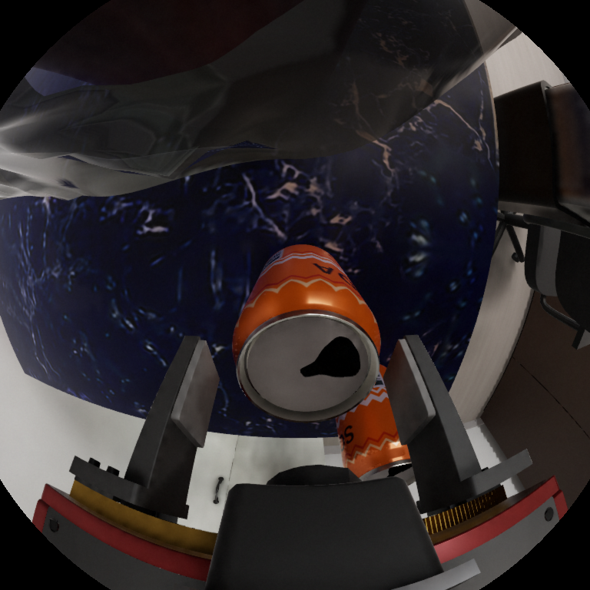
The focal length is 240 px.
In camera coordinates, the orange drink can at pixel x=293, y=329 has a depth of 0.084 meters.
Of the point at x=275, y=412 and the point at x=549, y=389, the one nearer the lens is the point at x=275, y=412.
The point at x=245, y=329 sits 0.089 meters from the camera.
